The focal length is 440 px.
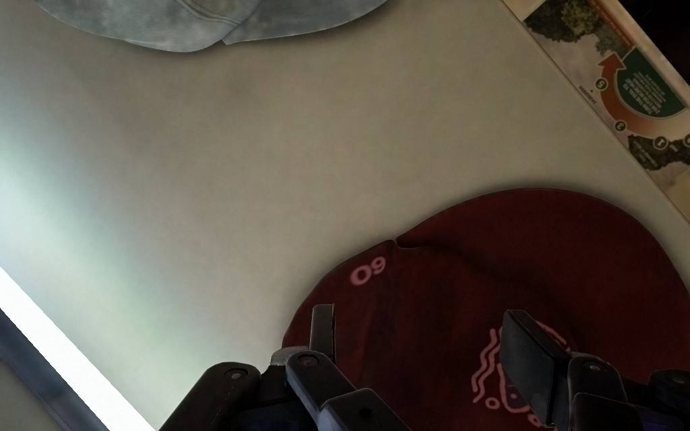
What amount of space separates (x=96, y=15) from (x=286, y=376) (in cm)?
23.3

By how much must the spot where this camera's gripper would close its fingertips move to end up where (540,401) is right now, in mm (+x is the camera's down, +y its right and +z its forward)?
(14, 32, -35)

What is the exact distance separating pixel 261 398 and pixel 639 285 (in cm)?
25.3

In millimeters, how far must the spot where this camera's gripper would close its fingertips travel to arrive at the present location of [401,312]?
97

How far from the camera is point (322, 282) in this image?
11.83 inches

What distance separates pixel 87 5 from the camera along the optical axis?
0.238m

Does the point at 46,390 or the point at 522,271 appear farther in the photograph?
the point at 46,390

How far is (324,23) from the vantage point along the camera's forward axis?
0.883ft

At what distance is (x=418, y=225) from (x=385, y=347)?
8.1cm

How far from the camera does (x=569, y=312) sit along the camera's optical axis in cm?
26.8

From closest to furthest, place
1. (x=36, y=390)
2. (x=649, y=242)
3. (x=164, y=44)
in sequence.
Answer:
(x=649, y=242) < (x=164, y=44) < (x=36, y=390)

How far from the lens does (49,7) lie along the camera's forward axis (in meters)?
0.249

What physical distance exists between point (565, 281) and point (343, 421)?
22.7 cm

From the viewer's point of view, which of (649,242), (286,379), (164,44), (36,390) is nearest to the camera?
(286,379)

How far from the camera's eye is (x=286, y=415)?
0.110 meters

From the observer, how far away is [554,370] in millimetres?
126

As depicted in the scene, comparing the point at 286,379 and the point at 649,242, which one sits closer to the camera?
the point at 286,379

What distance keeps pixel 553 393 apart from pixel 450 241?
163 mm

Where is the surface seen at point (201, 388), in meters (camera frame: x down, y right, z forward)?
(0.040, -0.033, 0.102)

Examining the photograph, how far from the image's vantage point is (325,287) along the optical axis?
29.3cm

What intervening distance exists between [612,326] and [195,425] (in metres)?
0.267

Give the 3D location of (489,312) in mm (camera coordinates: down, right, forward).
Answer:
(59, 88, 268)

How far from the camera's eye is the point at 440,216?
0.939ft

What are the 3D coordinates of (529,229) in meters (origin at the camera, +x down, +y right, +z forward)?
(0.009, 0.115, 0.273)

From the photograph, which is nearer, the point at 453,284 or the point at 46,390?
the point at 453,284

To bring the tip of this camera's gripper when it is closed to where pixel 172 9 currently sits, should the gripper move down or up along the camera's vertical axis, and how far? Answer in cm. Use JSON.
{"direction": "up", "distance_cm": 15.8}

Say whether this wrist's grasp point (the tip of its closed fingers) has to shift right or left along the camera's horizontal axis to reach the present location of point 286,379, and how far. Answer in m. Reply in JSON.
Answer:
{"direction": "left", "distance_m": 0.042}
